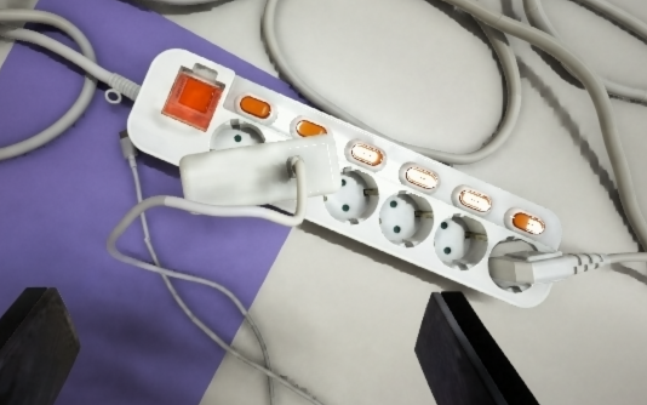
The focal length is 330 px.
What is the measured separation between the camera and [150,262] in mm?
240

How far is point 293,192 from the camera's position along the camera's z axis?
14.6 centimetres

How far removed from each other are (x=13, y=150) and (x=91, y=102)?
2.61 inches

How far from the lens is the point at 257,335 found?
0.254 metres

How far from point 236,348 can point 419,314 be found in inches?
5.98

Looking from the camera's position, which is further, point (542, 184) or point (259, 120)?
point (542, 184)

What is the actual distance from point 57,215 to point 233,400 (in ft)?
0.664

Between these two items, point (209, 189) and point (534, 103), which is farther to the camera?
point (534, 103)

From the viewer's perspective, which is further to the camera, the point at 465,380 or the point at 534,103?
the point at 534,103

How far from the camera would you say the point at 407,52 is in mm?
279

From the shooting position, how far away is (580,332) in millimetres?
318

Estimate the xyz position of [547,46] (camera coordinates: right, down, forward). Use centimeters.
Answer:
(16.1, -11.8, 27.1)

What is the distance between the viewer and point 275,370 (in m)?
0.265

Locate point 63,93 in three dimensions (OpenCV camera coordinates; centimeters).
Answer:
(-20.5, -8.5, 22.1)

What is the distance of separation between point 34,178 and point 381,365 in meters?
0.314

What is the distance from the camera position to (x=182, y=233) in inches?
9.63

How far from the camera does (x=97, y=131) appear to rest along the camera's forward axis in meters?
0.228

